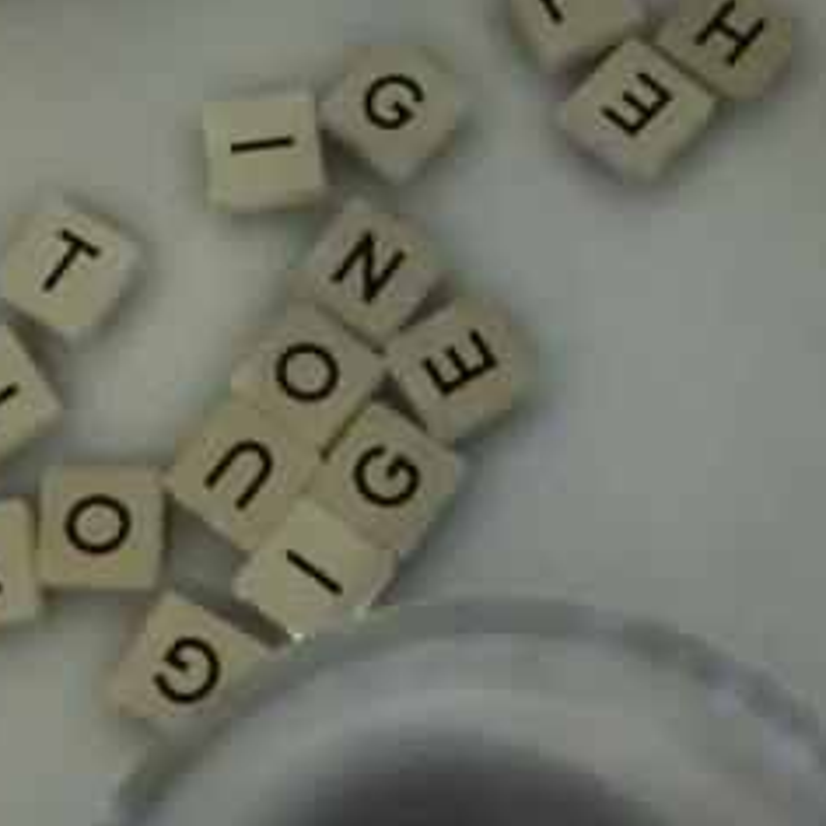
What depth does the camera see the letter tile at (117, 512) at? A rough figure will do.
9 in
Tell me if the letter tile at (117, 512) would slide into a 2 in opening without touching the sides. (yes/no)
yes
